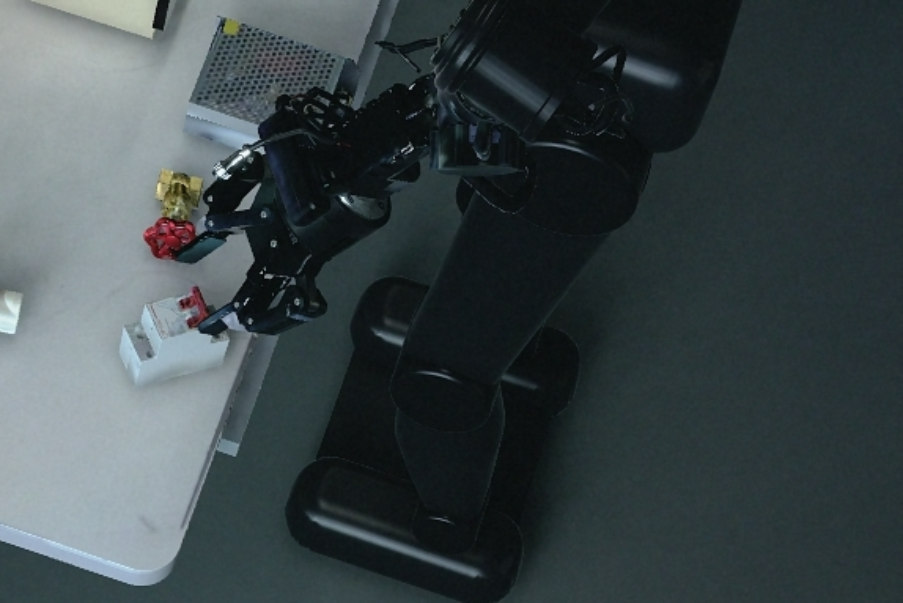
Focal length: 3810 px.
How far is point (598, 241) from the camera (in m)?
3.215
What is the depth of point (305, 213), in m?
2.727
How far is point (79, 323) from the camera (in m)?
2.979
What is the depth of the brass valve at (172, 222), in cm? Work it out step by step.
Physical size ~ 7.4 cm
Opposite edges: (163, 259), (186, 174)
Size in pixels = sqrt((186 - 163)**2 + (259 - 174)**2) = 88 px
Distance from the camera = focal length * physical size / size in pixels = 3810 * 7.4 / 88 = 320.4 cm
